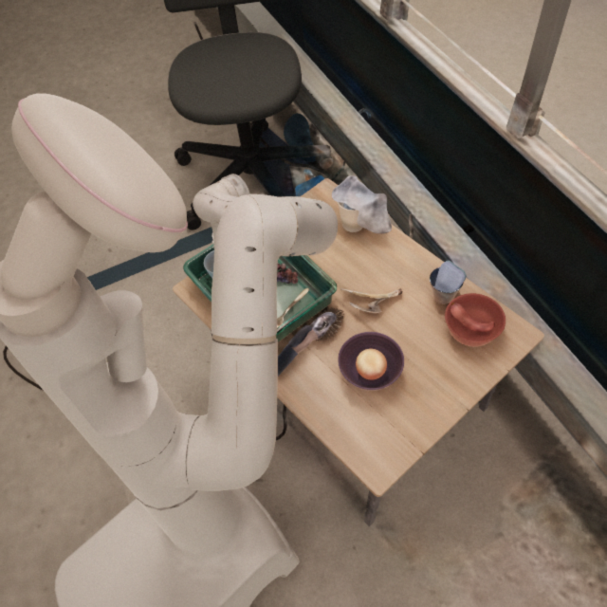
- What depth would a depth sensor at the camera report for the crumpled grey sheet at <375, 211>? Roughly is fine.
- 5 feet.
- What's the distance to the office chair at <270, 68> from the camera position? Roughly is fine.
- Looks like 7 feet.
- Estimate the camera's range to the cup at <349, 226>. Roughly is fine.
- I'd say 6 feet.
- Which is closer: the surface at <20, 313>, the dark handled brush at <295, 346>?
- The nearer one is the surface at <20, 313>.
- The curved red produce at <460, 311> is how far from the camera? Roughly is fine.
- I'd estimate 5 feet.
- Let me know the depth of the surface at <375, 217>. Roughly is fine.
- Depth: 5 feet.
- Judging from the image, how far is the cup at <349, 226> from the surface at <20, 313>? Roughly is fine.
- Just about 4 feet.
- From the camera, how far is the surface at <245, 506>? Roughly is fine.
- Depth: 5 feet.
